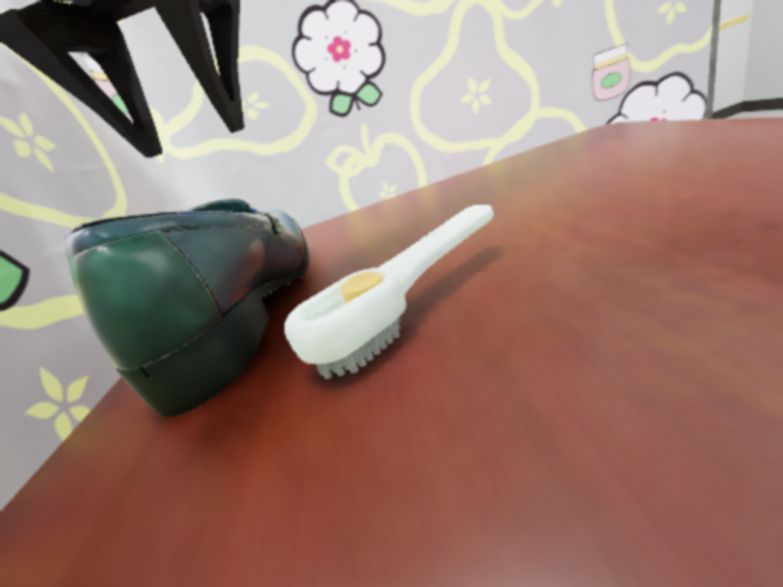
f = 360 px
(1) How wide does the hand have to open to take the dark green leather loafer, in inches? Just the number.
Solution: 4
